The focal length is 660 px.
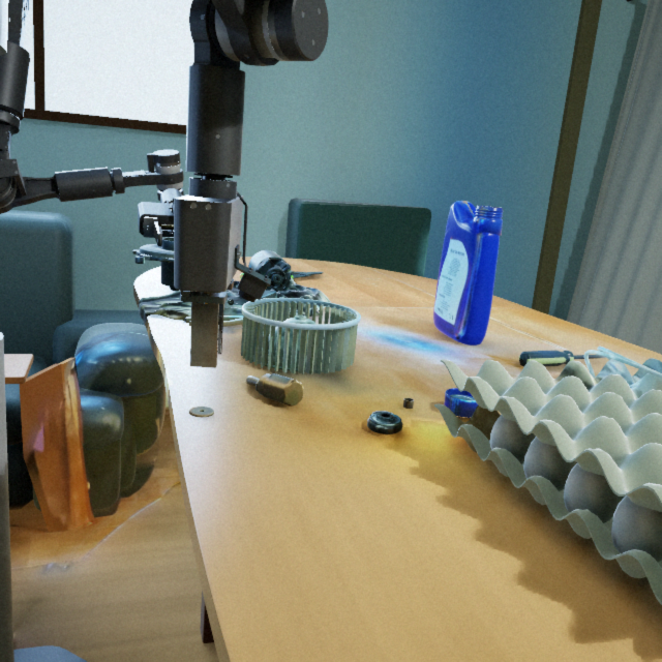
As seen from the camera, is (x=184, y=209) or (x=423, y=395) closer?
(x=184, y=209)

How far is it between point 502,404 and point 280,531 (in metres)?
0.205

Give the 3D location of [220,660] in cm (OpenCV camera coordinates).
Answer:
(-5.8, 17.5, 35.0)

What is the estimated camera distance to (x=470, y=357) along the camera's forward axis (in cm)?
93.6

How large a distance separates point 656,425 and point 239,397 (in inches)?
15.52

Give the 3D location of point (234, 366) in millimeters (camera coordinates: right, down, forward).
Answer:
(-117, 43, 797)

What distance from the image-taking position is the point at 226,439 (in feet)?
1.931

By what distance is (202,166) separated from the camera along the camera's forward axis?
22.11 inches

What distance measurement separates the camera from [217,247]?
20.86 inches

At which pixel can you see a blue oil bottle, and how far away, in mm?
(461,293), 989 mm

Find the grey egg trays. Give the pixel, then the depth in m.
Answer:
(566,437), 0.467 m

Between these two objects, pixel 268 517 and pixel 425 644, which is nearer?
pixel 425 644

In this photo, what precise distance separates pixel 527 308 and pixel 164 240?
726mm

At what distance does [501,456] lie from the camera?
0.519m

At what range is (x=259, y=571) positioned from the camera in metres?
0.403

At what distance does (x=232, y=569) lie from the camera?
1.320 ft

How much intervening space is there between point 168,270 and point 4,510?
1.613 ft

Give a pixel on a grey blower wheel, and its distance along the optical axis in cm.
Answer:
[293, 340], 77.9 cm

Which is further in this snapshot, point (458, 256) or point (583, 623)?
point (458, 256)

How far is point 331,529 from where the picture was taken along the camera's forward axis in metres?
0.457
